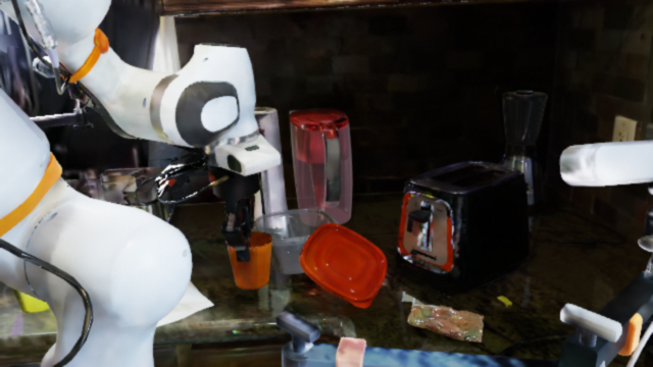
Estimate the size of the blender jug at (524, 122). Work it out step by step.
True size ≈ 13.3 cm
Edge pixels: (524, 90), (524, 145)
Size in pixels = 145 - 90 = 55 px
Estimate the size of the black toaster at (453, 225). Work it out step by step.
True size ≈ 25.0 cm
Edge pixels: (398, 228), (528, 223)
Size in pixels = √((528 - 398)² + (228 - 223)²) = 130 px
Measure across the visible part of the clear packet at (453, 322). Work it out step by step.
True size ≈ 11.2 cm
Edge pixels: (411, 309), (482, 331)
Size in pixels = √((482 - 411)² + (331 - 309)²) = 74 px
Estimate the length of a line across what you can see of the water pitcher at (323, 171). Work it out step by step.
True size ≈ 13.9 cm
Edge pixels: (294, 174), (351, 170)
Size in pixels = √((351 - 294)² + (174 - 170)²) = 57 px
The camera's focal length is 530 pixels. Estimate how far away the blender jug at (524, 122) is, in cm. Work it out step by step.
Distance = focal length · true size / size in pixels = 530 · 13.3 / 55 = 128.2 cm
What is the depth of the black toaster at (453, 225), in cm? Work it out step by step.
Distance = focal length · true size / size in pixels = 530 · 25.0 / 130 = 101.9 cm
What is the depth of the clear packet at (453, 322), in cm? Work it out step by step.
Distance = focal length · true size / size in pixels = 530 · 11.2 / 74 = 80.2 cm
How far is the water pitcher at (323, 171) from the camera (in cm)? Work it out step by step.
Distance = focal length · true size / size in pixels = 530 · 13.9 / 57 = 129.2 cm
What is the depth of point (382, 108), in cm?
143.0
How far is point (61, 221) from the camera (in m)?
0.48
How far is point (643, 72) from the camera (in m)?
1.07
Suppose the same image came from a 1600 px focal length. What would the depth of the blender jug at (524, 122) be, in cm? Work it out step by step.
Distance = focal length · true size / size in pixels = 1600 · 13.3 / 55 = 386.9 cm
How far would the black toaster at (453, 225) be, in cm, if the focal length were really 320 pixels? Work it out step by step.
Distance = focal length · true size / size in pixels = 320 · 25.0 / 130 = 61.5 cm
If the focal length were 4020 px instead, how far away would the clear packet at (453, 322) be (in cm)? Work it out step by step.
Distance = focal length · true size / size in pixels = 4020 · 11.2 / 74 = 608.4 cm
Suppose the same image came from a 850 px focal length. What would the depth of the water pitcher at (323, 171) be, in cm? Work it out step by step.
Distance = focal length · true size / size in pixels = 850 · 13.9 / 57 = 207.3 cm
